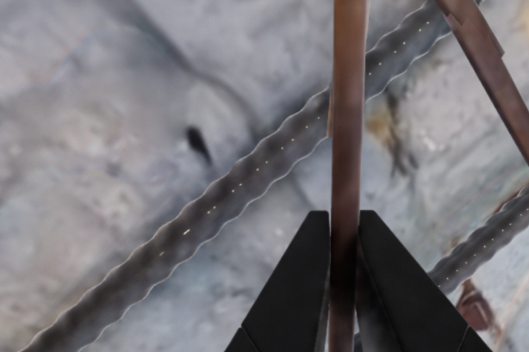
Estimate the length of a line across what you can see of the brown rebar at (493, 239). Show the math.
Real size ≈ 1.1 cm
Edge pixels: (481, 226), (501, 249)
Size in pixels = √((501 − 481)² + (249 − 226)²) = 30 px
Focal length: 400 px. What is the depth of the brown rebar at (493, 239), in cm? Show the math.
Distance from the camera = focal length × real size / size in pixels = 400 × 1.1 / 30 = 14.7 cm
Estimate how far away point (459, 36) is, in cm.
7.8
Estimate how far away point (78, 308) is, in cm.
10.5
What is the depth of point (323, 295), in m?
0.062
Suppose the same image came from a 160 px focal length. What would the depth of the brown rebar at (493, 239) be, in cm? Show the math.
Distance from the camera = focal length × real size / size in pixels = 160 × 1.1 / 30 = 5.9 cm
